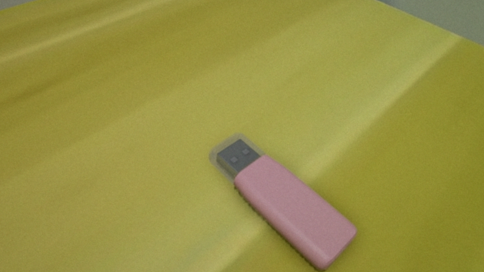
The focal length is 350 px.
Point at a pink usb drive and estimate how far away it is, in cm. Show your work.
Pixel: (300, 229)
Edges: (247, 166), (342, 252)
Size in the image = √((342 - 247)² + (252 - 166)²) = 128 px
Actual size ≈ 3.9 cm
Distance = focal length × actual size / size in the image = 350 × 3.9 / 128 = 10.7 cm
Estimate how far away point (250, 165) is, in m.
0.121
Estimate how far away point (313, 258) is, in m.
0.102
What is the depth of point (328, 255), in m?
0.101
